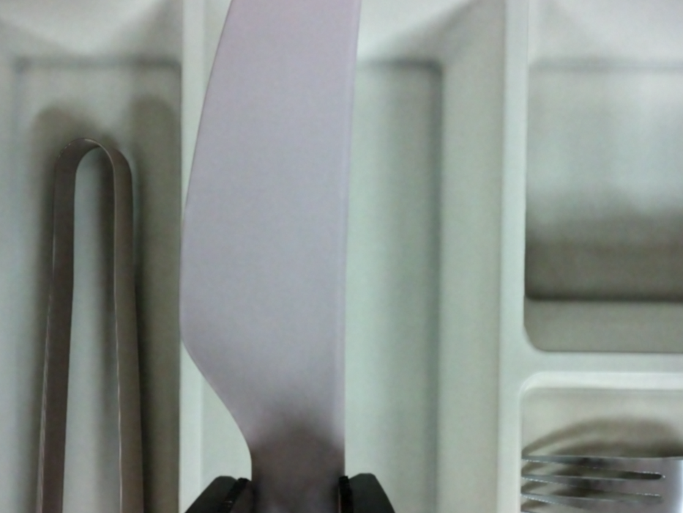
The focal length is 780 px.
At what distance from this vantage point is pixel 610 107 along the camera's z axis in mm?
245

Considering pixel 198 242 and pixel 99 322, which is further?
pixel 99 322

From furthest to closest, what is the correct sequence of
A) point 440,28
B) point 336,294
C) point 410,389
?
1. point 410,389
2. point 440,28
3. point 336,294

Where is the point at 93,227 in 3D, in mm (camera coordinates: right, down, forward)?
(-79, -9, 249)

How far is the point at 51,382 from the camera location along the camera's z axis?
241 millimetres

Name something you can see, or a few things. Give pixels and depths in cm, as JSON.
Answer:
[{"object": "pale pink knife", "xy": [230, 293], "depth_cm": 10.1}]

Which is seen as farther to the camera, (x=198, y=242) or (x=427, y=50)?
(x=427, y=50)

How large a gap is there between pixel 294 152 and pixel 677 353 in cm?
13.9

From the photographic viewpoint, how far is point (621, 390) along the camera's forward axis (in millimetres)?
245

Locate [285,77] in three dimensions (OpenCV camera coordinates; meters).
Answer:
(-0.007, -0.023, 0.101)

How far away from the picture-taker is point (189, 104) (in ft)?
0.654

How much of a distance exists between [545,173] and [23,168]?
6.51 inches

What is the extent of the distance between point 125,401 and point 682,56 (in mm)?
199

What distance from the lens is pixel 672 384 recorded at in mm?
226

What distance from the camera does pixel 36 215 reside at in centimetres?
24.9

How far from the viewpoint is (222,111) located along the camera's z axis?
0.102 m

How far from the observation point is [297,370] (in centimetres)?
9.8

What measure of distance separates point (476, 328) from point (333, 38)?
0.130m
